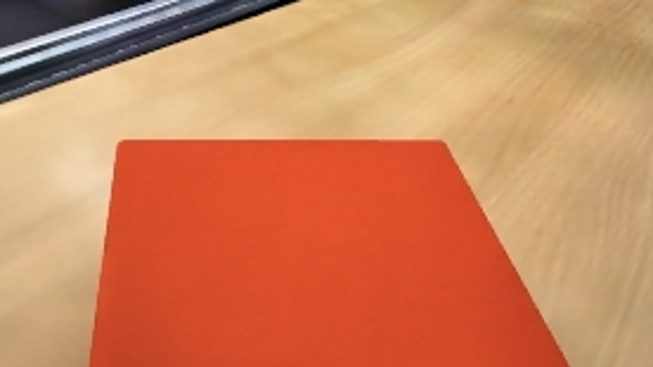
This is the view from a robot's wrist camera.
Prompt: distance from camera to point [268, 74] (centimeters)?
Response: 20.4 centimeters

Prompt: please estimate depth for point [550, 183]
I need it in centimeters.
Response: 19.7 centimeters

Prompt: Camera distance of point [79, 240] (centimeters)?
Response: 13.3 centimeters

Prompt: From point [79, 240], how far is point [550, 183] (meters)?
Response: 0.158 meters

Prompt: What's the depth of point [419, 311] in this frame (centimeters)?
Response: 8.1 centimeters

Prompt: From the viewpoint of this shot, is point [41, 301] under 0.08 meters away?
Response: no

